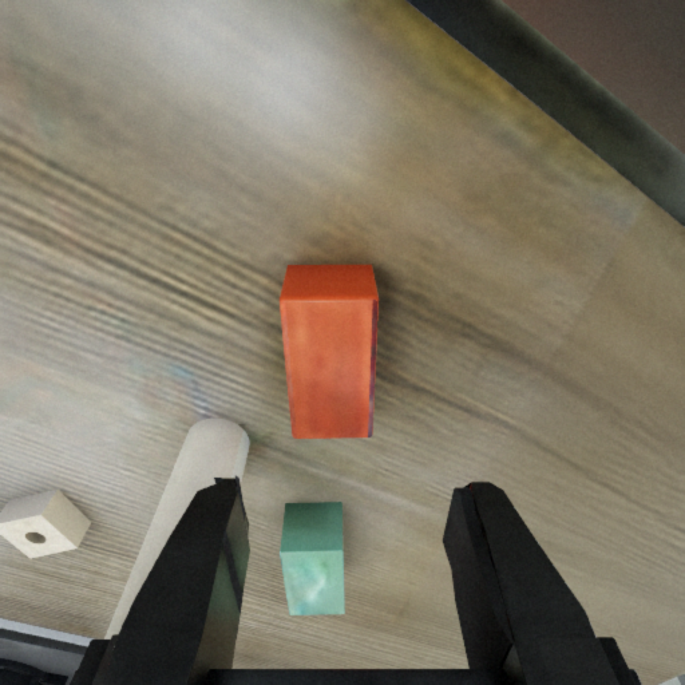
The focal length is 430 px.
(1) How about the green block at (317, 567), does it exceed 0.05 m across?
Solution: No.
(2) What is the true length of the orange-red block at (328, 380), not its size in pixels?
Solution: It's 0.064 m long.
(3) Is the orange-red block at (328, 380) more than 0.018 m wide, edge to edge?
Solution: Yes.
